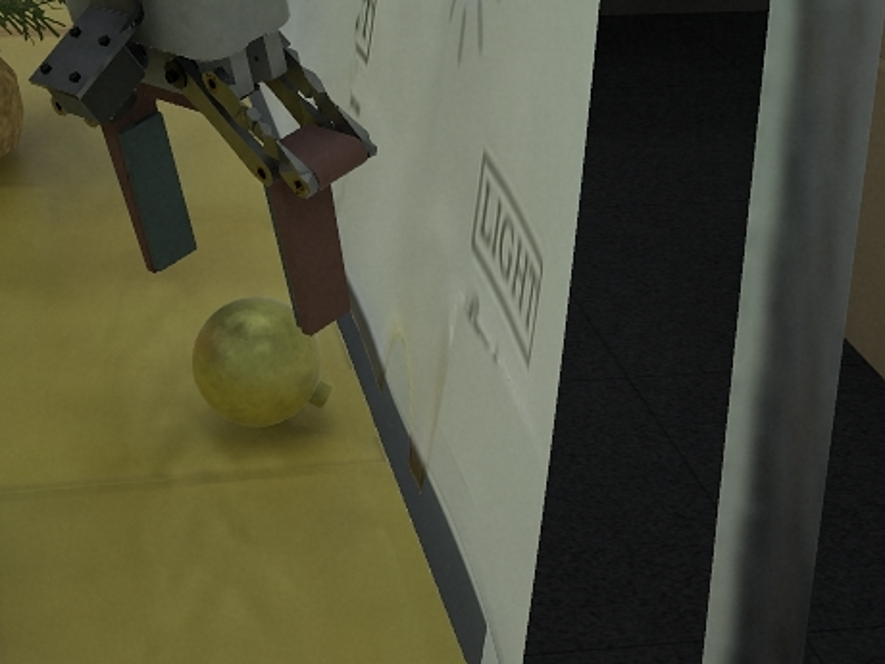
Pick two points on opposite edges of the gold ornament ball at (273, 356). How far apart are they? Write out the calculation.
True size ≈ 4.8 cm
Edge pixels: (194, 379), (319, 343)
Size in the image = √((319 − 194)² + (379 − 343)²) = 130 px
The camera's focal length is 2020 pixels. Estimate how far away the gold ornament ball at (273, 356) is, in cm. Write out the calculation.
Distance = focal length × true size / size in the image = 2020 × 4.8 / 130 = 74.6 cm
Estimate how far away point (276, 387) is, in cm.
74.0
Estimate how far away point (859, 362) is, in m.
2.601
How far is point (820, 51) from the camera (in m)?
0.423
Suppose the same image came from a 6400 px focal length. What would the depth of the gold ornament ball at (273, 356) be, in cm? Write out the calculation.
Distance = focal length × true size / size in the image = 6400 × 4.8 / 130 = 236.3 cm
